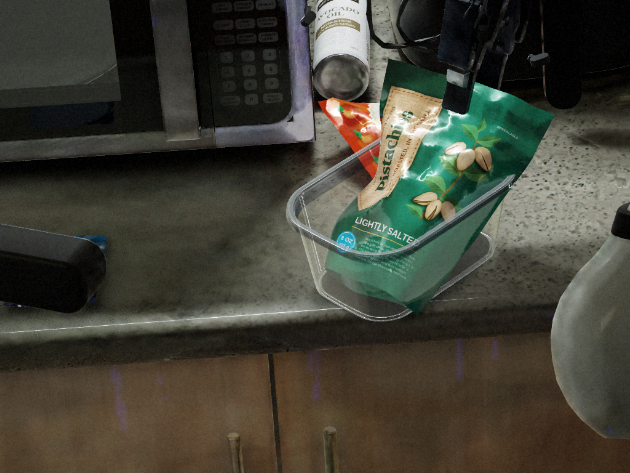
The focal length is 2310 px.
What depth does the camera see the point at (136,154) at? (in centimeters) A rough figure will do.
About 211 cm
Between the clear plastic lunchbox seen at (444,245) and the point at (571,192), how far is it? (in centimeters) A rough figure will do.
About 19 cm
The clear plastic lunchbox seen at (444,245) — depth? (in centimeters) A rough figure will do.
About 188 cm
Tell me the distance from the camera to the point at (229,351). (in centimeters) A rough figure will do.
About 191 cm
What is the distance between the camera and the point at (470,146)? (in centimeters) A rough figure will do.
About 191 cm
